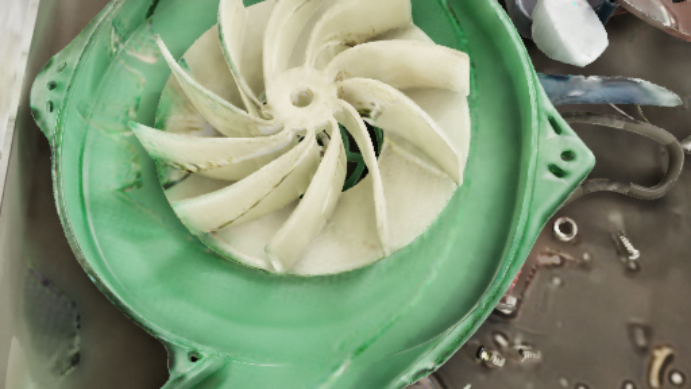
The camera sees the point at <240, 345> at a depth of 0.314 m.
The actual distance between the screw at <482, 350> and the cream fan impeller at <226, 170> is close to 0.125 m.
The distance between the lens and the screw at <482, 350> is 0.332 m.
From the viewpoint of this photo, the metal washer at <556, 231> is 0.354 m away.
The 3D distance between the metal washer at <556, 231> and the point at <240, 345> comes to 0.143 m.
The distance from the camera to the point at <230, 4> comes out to 0.335 m.
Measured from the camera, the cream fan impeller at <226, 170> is 0.326 m away.
